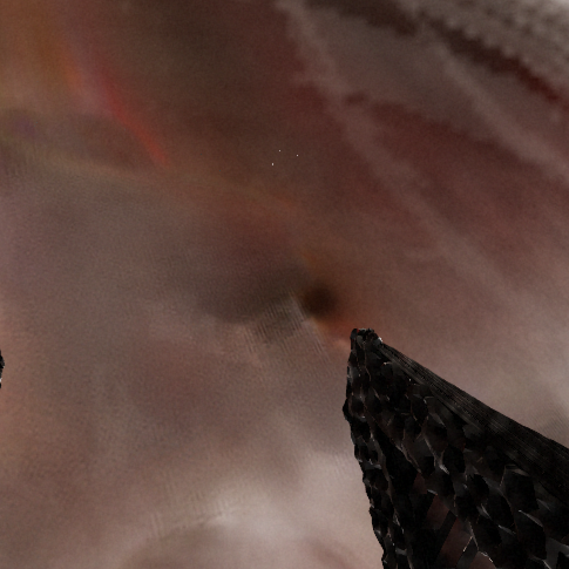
Operator: Which is more close to camera, the spot at pixel (290, 360) or the spot at pixel (9, 414)?
a. the spot at pixel (9, 414)
b. the spot at pixel (290, 360)
Robot: a.
Operator: Tell me the distance from the camera to the spot at pixel (194, 90).
a. 64.1 cm
b. 41.8 cm
c. 98.4 cm
Robot: a.
Operator: Is the spot at pixel (460, 324) at less than 200 cm from the camera?
a. No
b. Yes
Robot: b.
Operator: Who's closer to the camera, the spot at pixel (184, 391) or the spot at pixel (211, 112)?
a. the spot at pixel (211, 112)
b. the spot at pixel (184, 391)
Robot: b.
Operator: How far back from the lens is the spot at pixel (87, 229)?
a. 44.5 cm
b. 77.6 cm
Robot: a.
